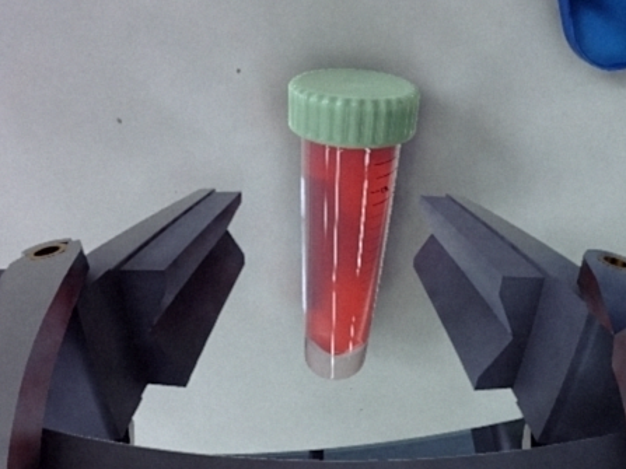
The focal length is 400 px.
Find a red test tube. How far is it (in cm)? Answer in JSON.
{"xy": [339, 319], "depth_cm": 13.7}
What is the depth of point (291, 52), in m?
0.101
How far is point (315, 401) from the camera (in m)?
0.231
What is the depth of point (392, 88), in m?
0.090
